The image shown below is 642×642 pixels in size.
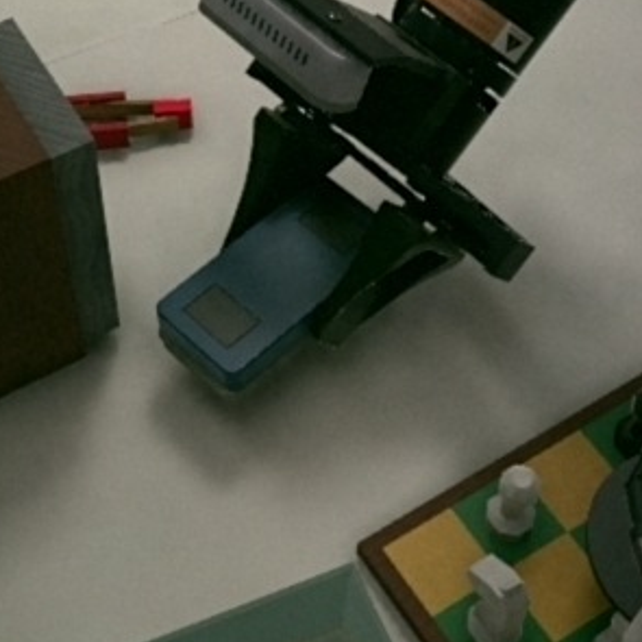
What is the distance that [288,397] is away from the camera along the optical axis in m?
0.690

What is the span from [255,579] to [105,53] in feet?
1.041

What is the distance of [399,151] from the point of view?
2.047 ft

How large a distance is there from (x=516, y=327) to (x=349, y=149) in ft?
0.403

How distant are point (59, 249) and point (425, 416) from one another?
7.42 inches

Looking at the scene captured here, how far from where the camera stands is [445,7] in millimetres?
626

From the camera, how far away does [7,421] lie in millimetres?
677

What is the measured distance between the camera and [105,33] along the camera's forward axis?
0.808 meters

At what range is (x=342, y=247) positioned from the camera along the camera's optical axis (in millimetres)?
672

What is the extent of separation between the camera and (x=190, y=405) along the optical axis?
2.248 feet

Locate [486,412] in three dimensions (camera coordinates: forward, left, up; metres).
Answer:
(0.690, -0.076, -0.042)

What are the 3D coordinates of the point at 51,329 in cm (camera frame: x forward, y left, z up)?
(66.1, 12.2, -0.4)

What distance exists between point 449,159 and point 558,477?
0.148 meters

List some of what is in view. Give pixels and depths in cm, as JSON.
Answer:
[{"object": "speaker grille", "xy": [81, 170], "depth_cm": 59.0}, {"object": "white knight", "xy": [486, 577], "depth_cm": 58.8}]

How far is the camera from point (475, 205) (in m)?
0.639
